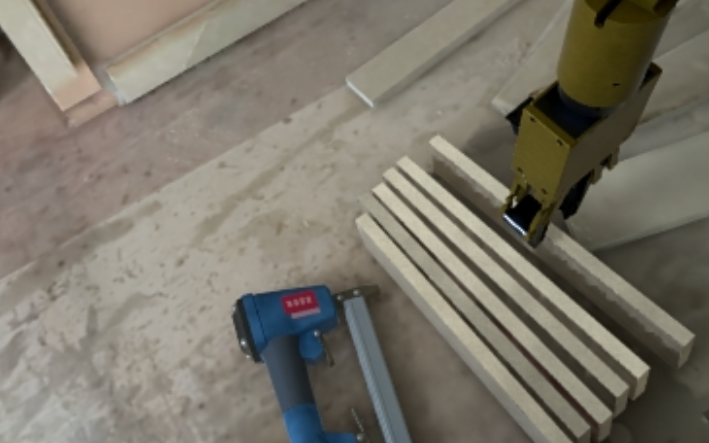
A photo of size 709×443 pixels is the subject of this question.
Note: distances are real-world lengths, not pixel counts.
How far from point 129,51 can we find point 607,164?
1.923 ft

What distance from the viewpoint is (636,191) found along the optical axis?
2.765ft

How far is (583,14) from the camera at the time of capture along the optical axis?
0.471 metres

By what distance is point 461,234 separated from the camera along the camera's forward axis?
80.6cm

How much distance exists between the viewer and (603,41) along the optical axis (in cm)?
47.6

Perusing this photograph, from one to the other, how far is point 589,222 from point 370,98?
274 mm

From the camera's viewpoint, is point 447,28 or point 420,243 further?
point 447,28

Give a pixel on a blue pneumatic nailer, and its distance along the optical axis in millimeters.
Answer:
(259, 325), 801 millimeters

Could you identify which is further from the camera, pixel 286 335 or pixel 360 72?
pixel 360 72

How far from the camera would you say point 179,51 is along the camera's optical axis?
102.8 centimetres

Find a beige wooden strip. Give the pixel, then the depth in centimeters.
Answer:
[566, 257], 78.6 centimeters

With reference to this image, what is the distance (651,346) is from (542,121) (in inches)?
12.02

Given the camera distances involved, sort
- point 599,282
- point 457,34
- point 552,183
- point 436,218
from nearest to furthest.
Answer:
point 552,183, point 599,282, point 436,218, point 457,34

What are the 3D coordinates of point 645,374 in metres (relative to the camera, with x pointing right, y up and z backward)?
(0.230, -0.121, -0.724)

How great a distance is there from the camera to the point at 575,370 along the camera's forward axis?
0.755 m

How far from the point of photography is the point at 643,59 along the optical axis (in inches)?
19.46

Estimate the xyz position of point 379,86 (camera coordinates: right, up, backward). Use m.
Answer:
(0.027, 0.153, -0.963)

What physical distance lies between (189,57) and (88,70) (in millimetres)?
128

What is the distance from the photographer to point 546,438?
70.6 centimetres
